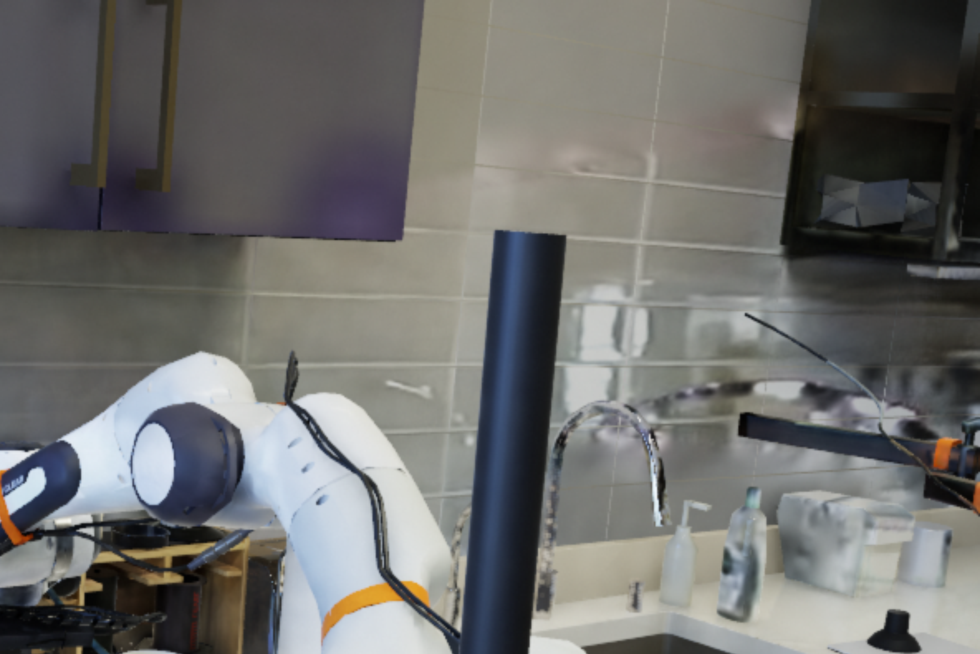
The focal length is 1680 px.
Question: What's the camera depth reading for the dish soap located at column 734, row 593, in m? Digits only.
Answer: 2.81

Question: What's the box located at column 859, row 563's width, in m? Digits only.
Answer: 0.22

